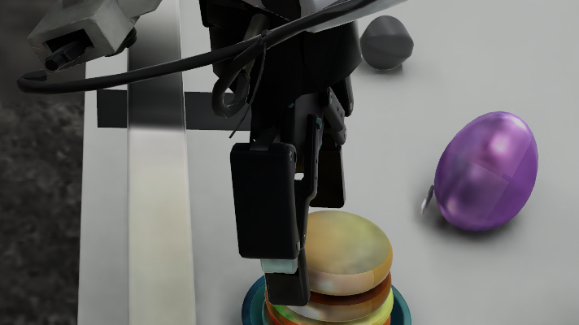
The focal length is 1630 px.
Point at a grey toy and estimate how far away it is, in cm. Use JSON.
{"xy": [388, 32], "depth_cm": 112.6}
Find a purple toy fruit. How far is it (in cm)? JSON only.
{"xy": [467, 183], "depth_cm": 97.2}
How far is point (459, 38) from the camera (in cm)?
119.8
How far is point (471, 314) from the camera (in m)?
0.94
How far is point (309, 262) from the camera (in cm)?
84.6
